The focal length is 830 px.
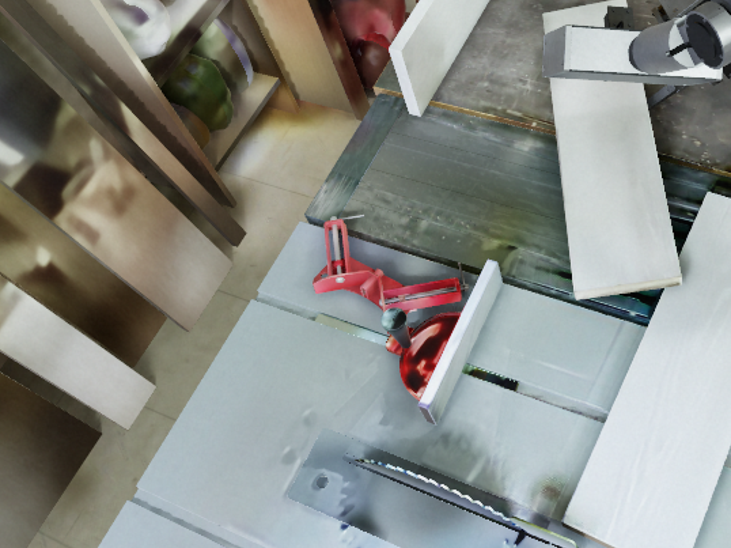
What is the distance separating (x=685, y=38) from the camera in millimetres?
647

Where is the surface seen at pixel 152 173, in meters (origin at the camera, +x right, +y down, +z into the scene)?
(-0.583, -0.284, 2.416)

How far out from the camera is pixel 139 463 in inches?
79.73

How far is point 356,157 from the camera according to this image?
1148 mm

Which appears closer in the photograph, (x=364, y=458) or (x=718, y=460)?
(x=718, y=460)

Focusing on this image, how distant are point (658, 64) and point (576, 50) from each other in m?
0.085

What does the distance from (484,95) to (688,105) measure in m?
0.279

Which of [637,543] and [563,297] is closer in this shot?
[637,543]

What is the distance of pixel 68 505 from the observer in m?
2.019

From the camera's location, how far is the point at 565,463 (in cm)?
85.9

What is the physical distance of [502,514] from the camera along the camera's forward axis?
82.3 cm

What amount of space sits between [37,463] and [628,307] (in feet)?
4.967

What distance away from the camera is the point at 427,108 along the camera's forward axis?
1161mm

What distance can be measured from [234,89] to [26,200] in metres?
0.696

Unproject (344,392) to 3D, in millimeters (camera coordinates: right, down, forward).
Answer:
(-21, 136, 972)

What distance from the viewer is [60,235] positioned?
196.2 cm
